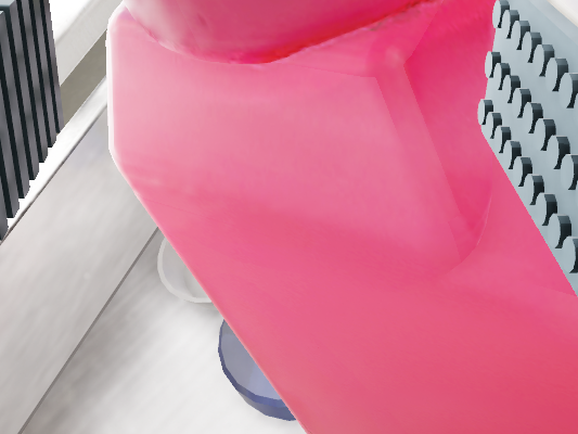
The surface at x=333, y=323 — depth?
26.8 centimeters.
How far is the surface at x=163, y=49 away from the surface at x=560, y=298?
12.4 centimeters.
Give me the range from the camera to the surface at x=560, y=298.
18.9 centimeters.
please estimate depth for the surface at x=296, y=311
27.6 centimeters.
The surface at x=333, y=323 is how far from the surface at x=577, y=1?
19.5 centimeters.
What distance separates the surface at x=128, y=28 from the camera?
23.1 centimeters.
